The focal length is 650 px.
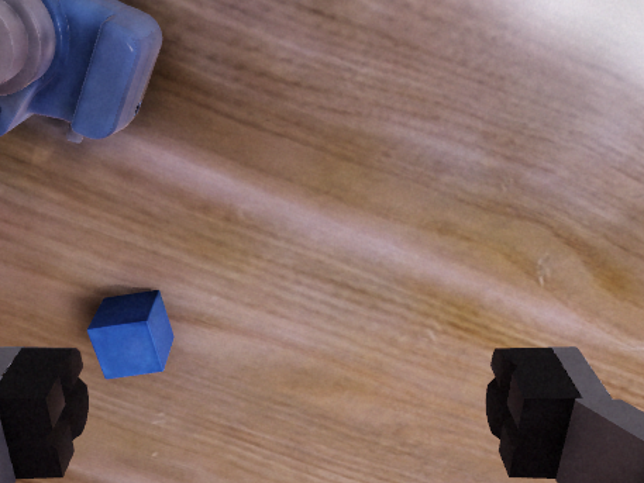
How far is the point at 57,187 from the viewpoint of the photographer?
0.259m

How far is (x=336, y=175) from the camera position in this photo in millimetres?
261

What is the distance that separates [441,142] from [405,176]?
0.019 metres

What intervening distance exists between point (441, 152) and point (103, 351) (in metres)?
0.158

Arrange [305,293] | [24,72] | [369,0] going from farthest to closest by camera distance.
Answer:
[305,293], [369,0], [24,72]

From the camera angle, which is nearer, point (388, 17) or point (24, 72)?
point (24, 72)

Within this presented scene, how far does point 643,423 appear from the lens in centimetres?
10.2

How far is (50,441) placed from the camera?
0.109 metres

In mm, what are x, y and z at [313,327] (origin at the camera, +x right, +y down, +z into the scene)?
(-4, 39, 292)

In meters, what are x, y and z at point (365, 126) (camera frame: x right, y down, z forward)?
(0.016, -0.045, 0.252)

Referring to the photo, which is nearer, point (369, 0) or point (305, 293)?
point (369, 0)

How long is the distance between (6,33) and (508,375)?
165 mm

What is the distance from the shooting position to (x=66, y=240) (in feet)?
0.885

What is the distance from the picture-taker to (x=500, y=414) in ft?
0.399

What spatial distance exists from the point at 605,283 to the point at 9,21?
249 mm

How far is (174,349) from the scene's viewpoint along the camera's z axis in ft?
0.969

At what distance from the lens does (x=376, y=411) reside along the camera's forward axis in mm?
314

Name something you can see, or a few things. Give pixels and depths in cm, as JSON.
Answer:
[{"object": "blue block", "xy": [126, 341], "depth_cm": 26.1}]
